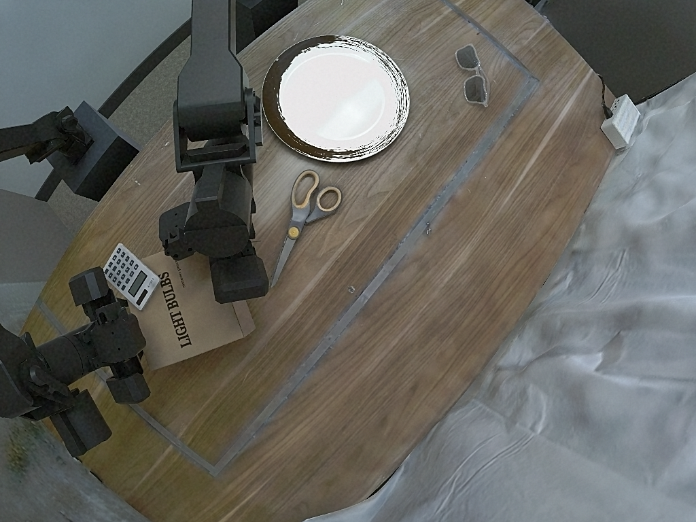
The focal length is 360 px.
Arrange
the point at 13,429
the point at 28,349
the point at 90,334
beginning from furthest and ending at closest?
the point at 13,429 > the point at 90,334 > the point at 28,349

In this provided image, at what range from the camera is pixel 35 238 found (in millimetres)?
988

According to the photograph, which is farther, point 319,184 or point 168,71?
point 168,71

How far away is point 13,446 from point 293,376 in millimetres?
580

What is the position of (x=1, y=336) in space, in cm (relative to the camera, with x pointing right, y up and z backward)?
(-32.7, -7.1, -21.6)

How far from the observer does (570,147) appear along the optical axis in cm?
65.0

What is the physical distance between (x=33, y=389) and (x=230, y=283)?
0.23 metres

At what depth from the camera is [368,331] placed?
585mm

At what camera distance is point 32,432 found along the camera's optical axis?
0.45 metres

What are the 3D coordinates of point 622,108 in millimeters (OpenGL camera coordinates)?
(668, 371, -627)

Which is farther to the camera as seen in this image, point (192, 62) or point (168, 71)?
point (168, 71)

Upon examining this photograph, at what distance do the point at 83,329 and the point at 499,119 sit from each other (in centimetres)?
77.6

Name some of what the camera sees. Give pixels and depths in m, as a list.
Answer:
- white calculator (125, 279): 0.428 m
- white plate (331, 100): 0.583 m
- sunglasses (474, 91): 0.606 m
- white power outlet box (619, 132): 0.622 m

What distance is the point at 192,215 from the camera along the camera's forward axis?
10.55 inches

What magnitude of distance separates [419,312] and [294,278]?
218 millimetres

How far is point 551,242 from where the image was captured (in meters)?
0.64

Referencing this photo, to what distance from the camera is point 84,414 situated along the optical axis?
0.29m

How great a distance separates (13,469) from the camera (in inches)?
13.63
